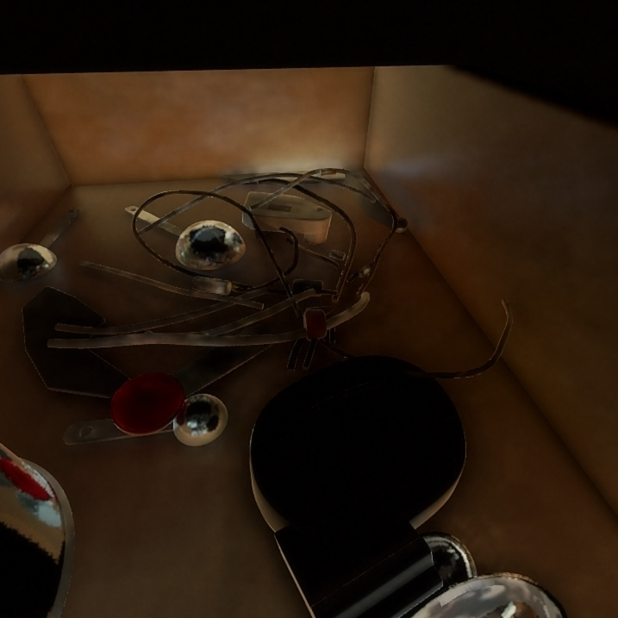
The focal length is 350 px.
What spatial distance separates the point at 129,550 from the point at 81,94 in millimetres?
277

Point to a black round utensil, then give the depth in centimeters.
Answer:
(312, 485), 9.4 centimeters

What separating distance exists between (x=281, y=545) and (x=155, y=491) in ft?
0.152

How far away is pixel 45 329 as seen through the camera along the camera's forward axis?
152mm

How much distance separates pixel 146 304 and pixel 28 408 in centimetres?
6.3

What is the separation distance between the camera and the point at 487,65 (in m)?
0.170

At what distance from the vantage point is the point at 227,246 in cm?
19.3

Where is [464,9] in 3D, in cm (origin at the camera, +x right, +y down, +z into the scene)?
(3.1, -6.0, 6.8)

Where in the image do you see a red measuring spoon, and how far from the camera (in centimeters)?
(154,398), 12.7 centimeters

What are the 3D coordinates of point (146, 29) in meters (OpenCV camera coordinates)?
(-0.030, -0.052, 0.063)

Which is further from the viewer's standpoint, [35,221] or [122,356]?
[35,221]

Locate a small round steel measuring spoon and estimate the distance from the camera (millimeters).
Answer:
(212, 421), 118 millimeters

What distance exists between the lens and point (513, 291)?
137mm

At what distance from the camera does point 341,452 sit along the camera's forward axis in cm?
10.0

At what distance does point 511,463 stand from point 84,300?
7.77 inches

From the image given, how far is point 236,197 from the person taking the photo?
26.1 cm

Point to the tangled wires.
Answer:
[212,284]

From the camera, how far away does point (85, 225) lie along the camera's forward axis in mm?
229

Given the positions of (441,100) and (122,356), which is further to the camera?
(441,100)

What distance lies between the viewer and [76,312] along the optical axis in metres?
0.161

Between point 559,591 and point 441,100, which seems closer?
point 559,591
